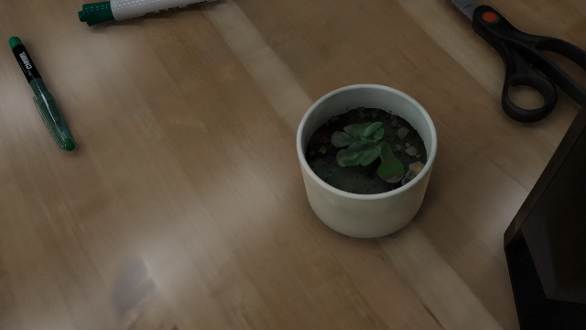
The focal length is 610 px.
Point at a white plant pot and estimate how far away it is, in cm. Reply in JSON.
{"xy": [370, 146], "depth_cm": 35.5}
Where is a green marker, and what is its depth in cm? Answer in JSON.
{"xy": [31, 73], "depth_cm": 46.2}
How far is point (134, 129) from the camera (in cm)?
43.8
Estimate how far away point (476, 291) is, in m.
0.352
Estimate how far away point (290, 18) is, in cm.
48.5
